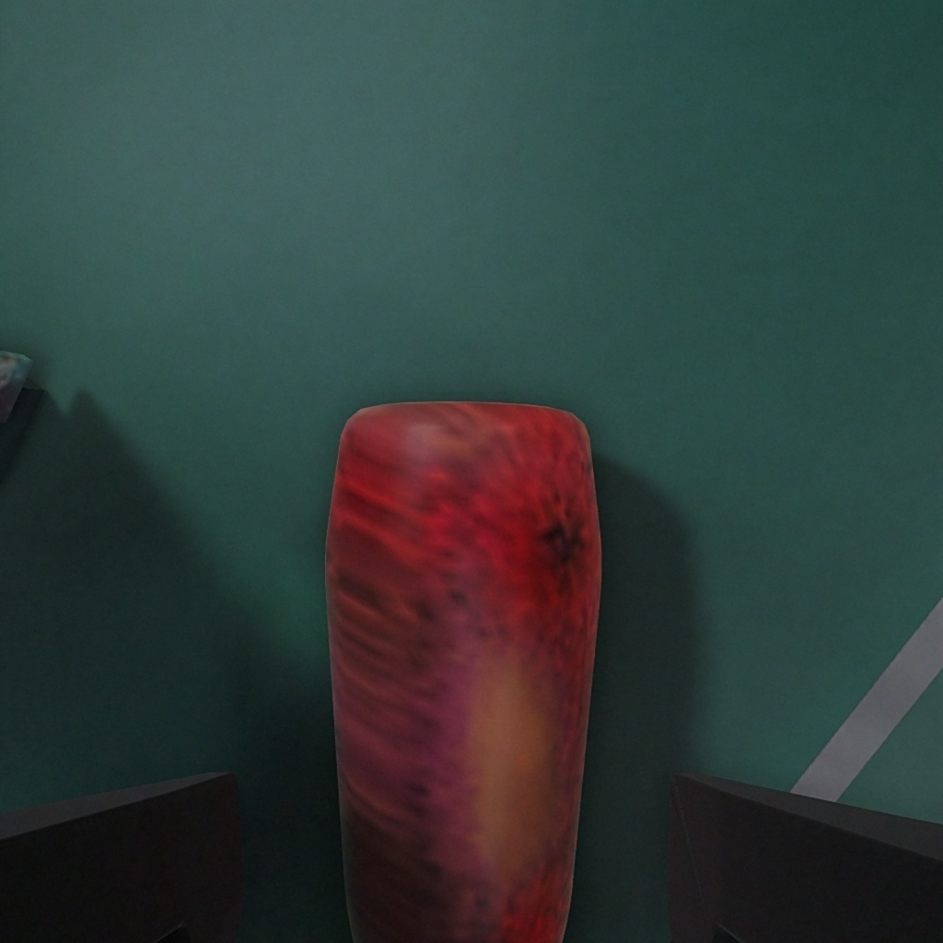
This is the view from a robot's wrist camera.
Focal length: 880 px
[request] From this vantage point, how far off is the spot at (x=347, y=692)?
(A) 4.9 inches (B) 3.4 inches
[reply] (B)
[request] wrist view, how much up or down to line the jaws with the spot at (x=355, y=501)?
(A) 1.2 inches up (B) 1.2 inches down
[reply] (A)
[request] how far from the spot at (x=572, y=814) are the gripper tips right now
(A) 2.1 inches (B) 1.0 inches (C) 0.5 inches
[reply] (C)
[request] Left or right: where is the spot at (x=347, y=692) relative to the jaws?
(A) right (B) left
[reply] (B)
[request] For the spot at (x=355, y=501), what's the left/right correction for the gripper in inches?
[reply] 0.4 inches to the left.
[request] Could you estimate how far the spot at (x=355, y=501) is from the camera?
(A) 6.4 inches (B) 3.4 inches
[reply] (B)
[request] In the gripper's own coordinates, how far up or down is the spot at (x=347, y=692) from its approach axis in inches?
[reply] 0.5 inches up.
